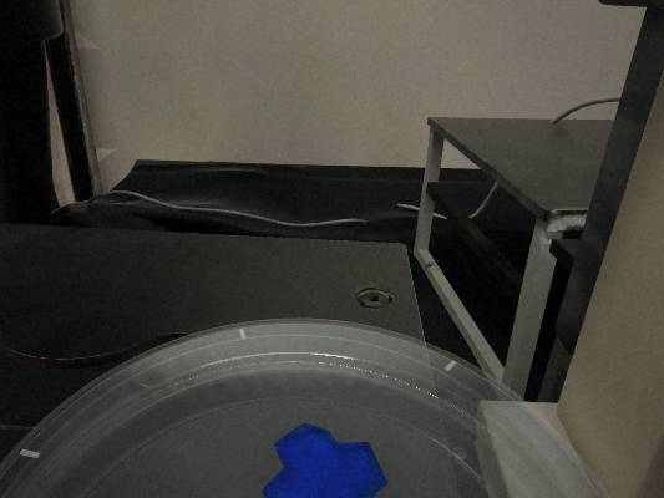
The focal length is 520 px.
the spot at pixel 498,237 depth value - 657 mm
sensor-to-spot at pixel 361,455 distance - 81 mm
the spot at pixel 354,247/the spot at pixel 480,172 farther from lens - the spot at pixel 480,172
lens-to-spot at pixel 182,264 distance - 173 mm
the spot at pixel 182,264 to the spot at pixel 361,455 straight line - 110 mm
